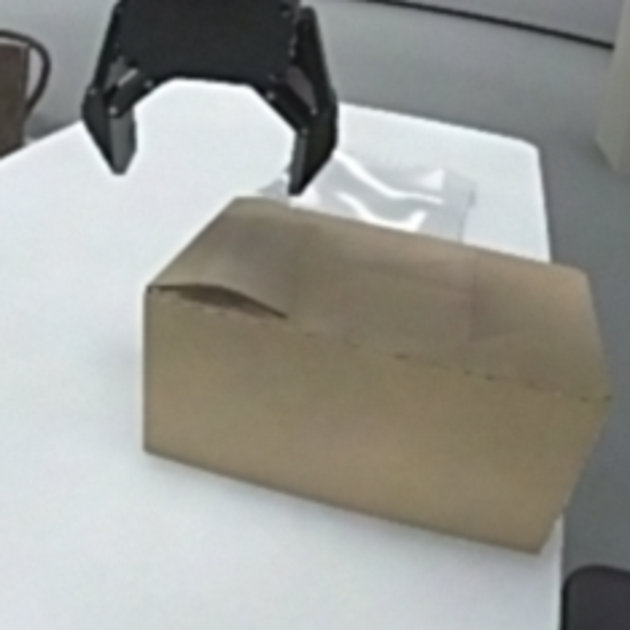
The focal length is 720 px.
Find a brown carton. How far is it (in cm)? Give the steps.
Location: (386, 429)
Endpoints: (143, 317), (602, 423)
Apparent size = √((602 − 143)² + (423 − 317)²) = 471 px
Physical size ≈ 21.8 cm
Depth = focal length × physical size ÷ apparent size = 720 × 21.8 ÷ 471 = 33.3 cm
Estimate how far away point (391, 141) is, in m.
0.951
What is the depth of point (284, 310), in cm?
32.6
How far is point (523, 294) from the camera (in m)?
0.365
